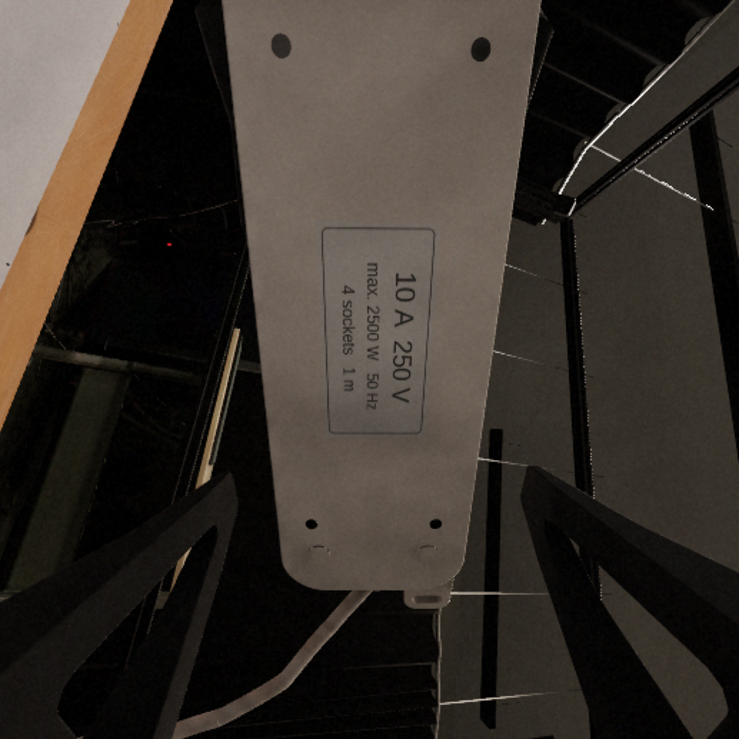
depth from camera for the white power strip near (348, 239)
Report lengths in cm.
Depth: 9.3 centimetres.
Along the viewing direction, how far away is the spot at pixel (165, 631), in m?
Estimated at 0.088 metres.
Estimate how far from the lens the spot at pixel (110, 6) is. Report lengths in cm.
Maybe 24.4 centimetres.
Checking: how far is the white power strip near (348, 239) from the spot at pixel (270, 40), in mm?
That's roughly 44 millimetres.
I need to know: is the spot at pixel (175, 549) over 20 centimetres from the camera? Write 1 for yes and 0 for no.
0
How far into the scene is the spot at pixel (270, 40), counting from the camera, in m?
Roughly 0.076 metres from the viewpoint.
